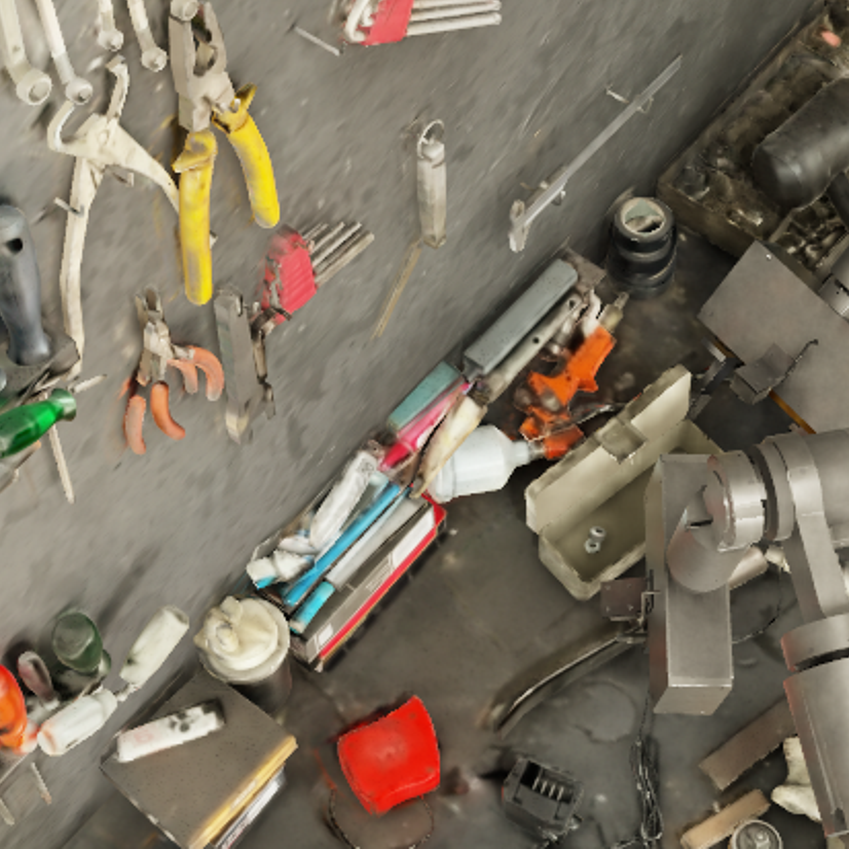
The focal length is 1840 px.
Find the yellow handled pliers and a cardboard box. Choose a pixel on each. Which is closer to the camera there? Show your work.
Yellow handled pliers: pixel (196, 253), depth ≈ 104.6 cm
Cardboard box: pixel (212, 780), depth ≈ 134.2 cm
Compare the depths: 104.6 < 134.2
Answer: yellow handled pliers
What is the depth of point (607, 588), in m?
1.33
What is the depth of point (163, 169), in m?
1.00
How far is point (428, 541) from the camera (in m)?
1.49
